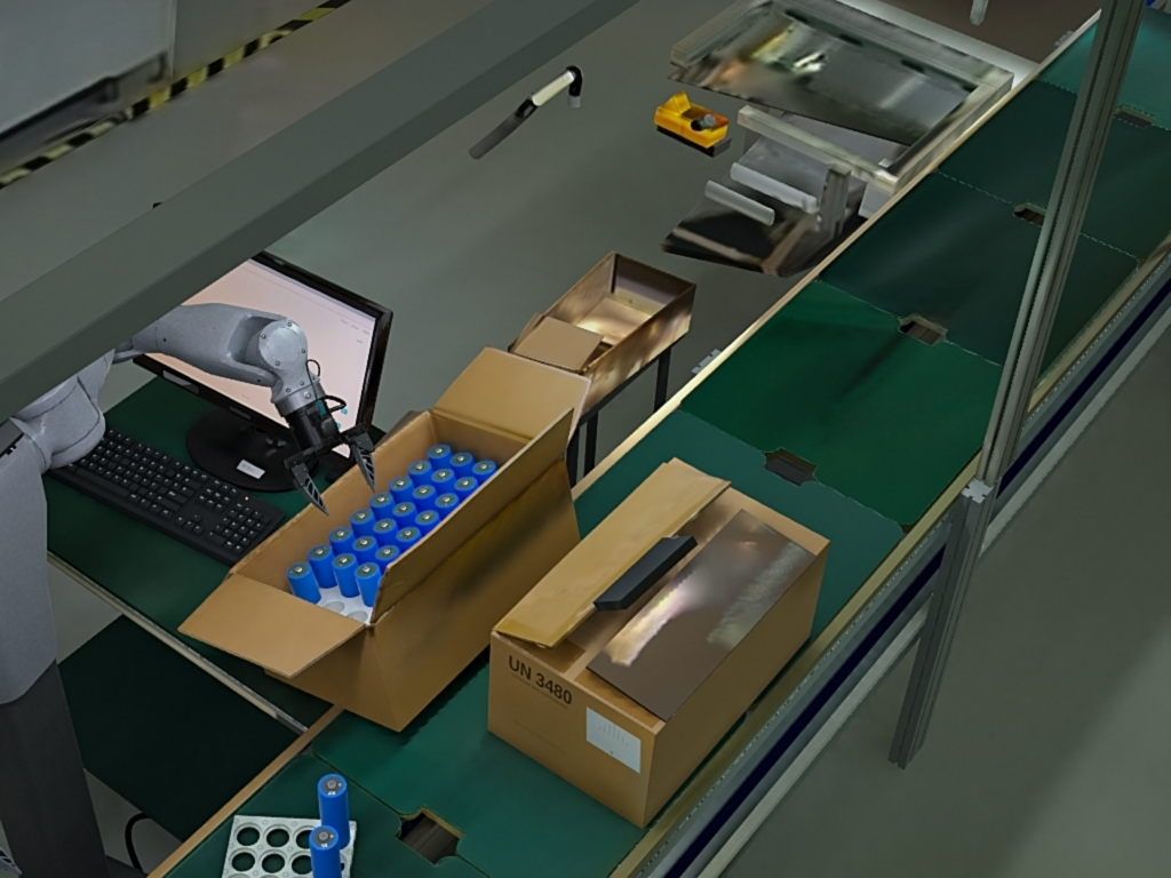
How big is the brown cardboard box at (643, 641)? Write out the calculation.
Physical span ≈ 53.1 cm
Edges: (539, 762), (761, 504)
Apparent span = √((761 − 539)² + (762 − 504)²) = 340 px
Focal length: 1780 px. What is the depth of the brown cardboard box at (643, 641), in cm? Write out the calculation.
Depth = focal length × physical span ÷ apparent span = 1780 × 53.1 ÷ 340 = 278.0 cm
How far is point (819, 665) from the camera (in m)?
2.985
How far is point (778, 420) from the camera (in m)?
3.286
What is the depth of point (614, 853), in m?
2.595
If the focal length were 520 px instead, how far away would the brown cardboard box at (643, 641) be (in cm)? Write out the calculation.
Depth = focal length × physical span ÷ apparent span = 520 × 53.1 ÷ 340 = 81.2 cm
